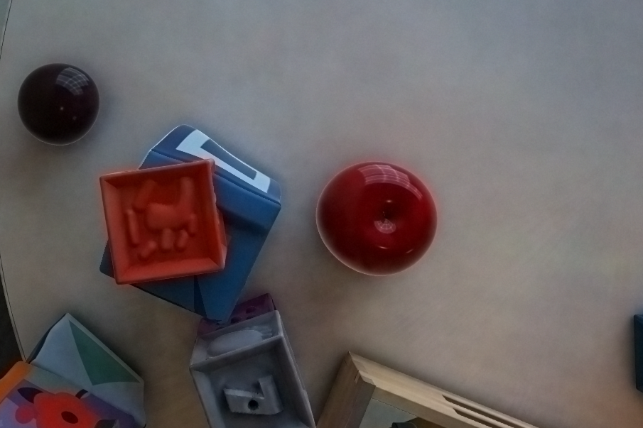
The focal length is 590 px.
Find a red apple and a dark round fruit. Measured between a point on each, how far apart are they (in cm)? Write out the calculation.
Red apple: pixel (370, 208), depth ≈ 34.9 cm
Dark round fruit: pixel (58, 119), depth ≈ 37.1 cm
Offset across the image ≈ 20.0 cm
Depth offset = 37.1 − 34.9 = 2.2 cm
Total distance = √(offset across the image² + depth offset²) = √(20.0² + 2.2²) = 20.1 cm
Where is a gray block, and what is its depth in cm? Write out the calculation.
Location: (222, 364)
Edges: (201, 403), (299, 369)
Size in pixels = √((299 − 201)² + (403 − 369)²) = 104 px
True size ≈ 5.5 cm
Depth = focal length × true size ÷ size in pixels = 590 × 5.5 ÷ 104 = 31.2 cm
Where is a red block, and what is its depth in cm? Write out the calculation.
Location: (148, 239)
Edges: (156, 167), (172, 278)
Size in pixels = √((172 − 156)² + (278 − 167)²) = 112 px
True size ≈ 5.4 cm
Depth = focal length × true size ÷ size in pixels = 590 × 5.4 ÷ 112 = 28.4 cm
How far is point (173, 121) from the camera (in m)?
0.42
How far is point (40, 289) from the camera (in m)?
0.42
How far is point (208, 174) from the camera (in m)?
0.28
